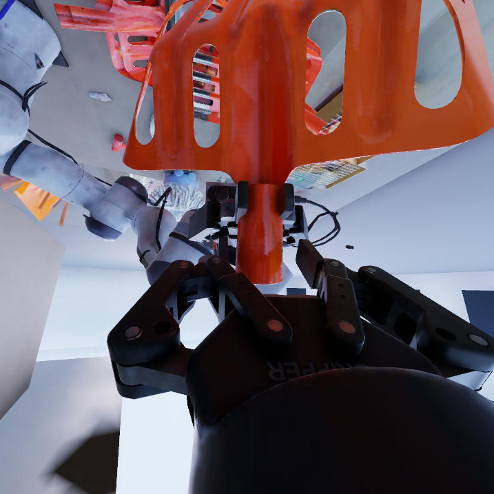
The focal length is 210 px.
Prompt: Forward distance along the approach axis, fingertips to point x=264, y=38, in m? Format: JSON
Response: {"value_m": 0.044}

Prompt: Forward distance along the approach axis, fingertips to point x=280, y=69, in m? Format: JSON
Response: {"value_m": 0.028}

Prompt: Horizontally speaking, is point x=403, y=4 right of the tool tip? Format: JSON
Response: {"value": true}

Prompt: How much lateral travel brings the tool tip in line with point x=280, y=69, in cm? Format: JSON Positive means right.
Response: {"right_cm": 1.1}

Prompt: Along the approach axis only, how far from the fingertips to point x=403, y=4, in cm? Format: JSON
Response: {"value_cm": 0.6}

